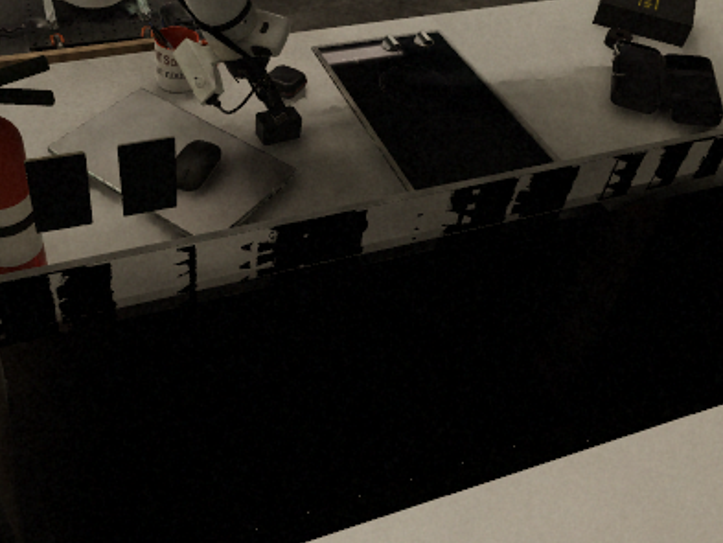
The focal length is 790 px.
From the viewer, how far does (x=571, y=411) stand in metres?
2.131

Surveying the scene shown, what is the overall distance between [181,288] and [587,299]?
104.7 centimetres

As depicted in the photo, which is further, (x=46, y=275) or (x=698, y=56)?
(x=698, y=56)

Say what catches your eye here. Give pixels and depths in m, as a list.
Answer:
- red fire extinguisher (8, 214): 0.940 m
- open black case (698, 91): 1.667 m

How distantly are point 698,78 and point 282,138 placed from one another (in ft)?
2.986

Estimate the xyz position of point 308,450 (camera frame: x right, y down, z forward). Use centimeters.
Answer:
(-13.1, 40.7, 185.5)

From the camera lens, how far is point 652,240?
1638 mm

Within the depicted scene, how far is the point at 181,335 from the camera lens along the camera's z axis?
1229 millimetres

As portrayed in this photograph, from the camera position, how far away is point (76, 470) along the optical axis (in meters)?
1.386

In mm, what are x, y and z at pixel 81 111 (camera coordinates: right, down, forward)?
(-511, -291, 1380)

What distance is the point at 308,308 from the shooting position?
1.518 meters

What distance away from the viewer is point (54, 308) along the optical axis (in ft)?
3.436

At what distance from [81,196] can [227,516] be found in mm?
1067

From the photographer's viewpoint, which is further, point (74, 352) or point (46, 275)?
point (74, 352)

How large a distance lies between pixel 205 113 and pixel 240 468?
71.7 centimetres

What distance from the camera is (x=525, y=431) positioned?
6.918 feet

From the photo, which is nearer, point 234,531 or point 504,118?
point 504,118

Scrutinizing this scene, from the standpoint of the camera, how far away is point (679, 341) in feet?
6.810
